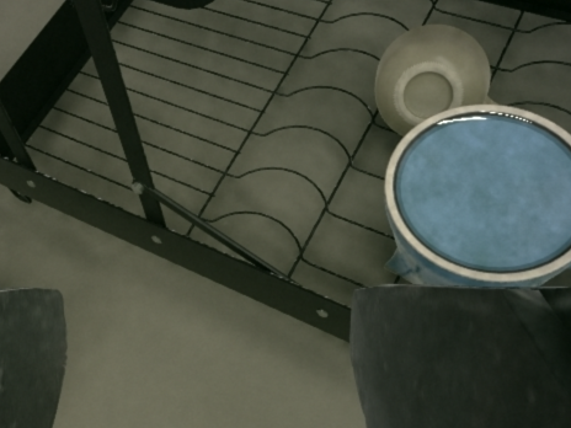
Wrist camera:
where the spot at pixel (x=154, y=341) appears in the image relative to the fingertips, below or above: Below
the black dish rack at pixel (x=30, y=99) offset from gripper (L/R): Left by 12.5 centimeters
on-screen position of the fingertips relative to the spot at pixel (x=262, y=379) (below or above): Above
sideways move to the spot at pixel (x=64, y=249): Left by 9.8 centimeters
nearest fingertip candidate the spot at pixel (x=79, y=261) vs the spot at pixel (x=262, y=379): The spot at pixel (x=262, y=379)
